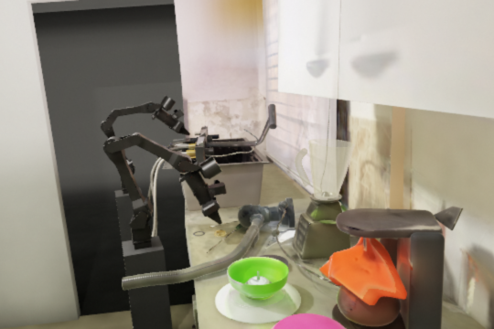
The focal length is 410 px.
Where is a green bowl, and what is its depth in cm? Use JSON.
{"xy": [243, 273], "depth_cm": 112.5}
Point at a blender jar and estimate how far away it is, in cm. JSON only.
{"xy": [333, 175], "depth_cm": 123.2}
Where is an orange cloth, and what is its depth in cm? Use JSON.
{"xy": [365, 281], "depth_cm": 82.8}
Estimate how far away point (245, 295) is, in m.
1.052
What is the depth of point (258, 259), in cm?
113.9
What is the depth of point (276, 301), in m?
1.028
